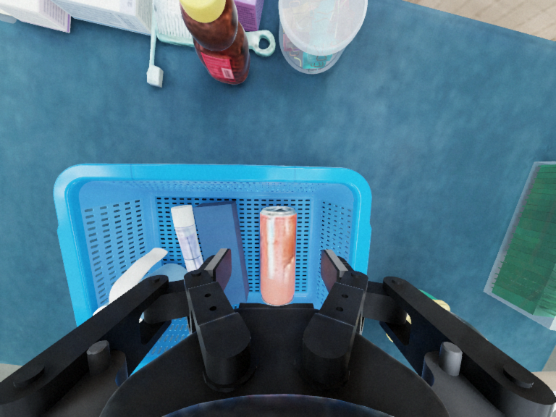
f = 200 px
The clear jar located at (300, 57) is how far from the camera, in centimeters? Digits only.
25.8
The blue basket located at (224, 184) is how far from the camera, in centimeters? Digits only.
25.2
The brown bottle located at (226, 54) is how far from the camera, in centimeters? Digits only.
22.3
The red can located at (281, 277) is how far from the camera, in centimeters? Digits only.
28.9
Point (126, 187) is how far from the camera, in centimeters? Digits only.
26.3
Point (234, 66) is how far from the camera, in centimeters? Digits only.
24.1
